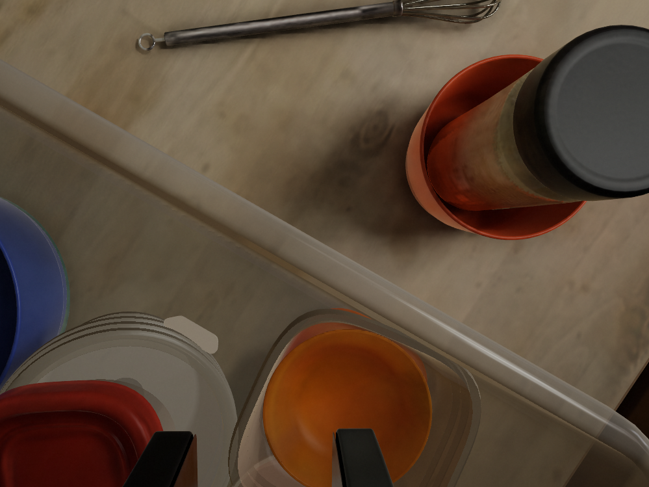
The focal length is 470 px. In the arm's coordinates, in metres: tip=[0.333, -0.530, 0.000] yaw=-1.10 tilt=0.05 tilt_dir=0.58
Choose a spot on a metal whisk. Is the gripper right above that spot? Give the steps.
Metal whisk: at (392, 8)
Spot straight below the gripper: (277, 349)
Gap right in the picture ≈ 0.055 m
Gap up in the picture ≈ 0.155 m
Picture right, in the arm's axes = (cos(yaw), sin(yaw)) = (cos(-1.10), sin(-1.10)) = (0.454, -0.891)
Picture up, in the arm's axes = (-sin(yaw), cos(yaw)) = (0.891, 0.454)
Move = gap right * picture right + gap up * picture up = 0.055 * (0.454, -0.891) + 0.155 * (0.891, 0.454) = (0.163, 0.021) m
New position = tip + move = (0.333, -0.530) + (0.163, 0.021) = (0.496, -0.509) m
Distance to move = sqrt(0.163^2 + 0.021^2) = 0.164 m
Lined up (within 0.02 m)? 0.164 >= 0.02, so no
